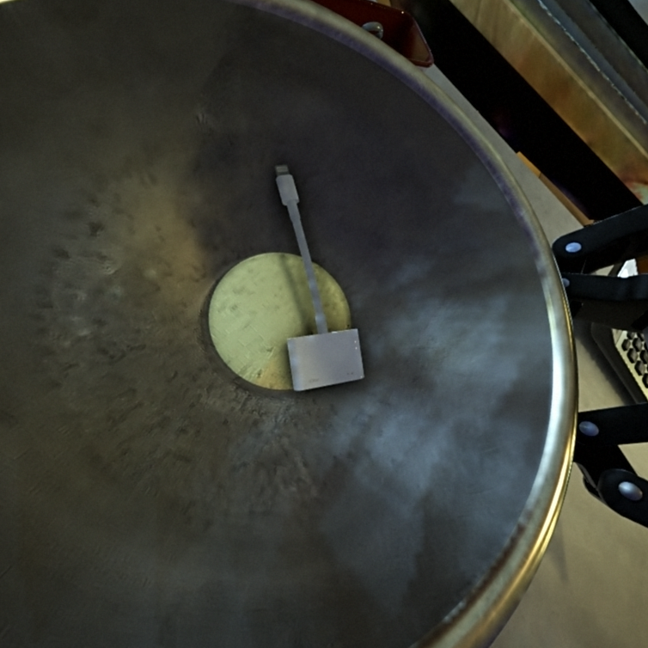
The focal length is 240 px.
Question: How much distance lies between point <487, 217> and the white cable adapter at <317, 352>, point to point?
(A) 10.3cm (B) 37.4cm (C) 15.8cm (D) 24.3cm
Answer: (A) 10.3cm

Question: What's the camera depth reading for the white cable adapter at <317, 352>?
(A) 8.3cm (B) 5.9cm (C) 11.8cm (D) 16.8cm
Answer: (C) 11.8cm

Question: Which one is deeper in the image, point <372, 279> or point <113, 198>?
(A) point <113, 198> (B) point <372, 279>
Answer: (B) point <372, 279>

Question: Of point <256, 551> and point <184, 276>, which sits deeper in the scene?
(A) point <256, 551> (B) point <184, 276>
Answer: (B) point <184, 276>

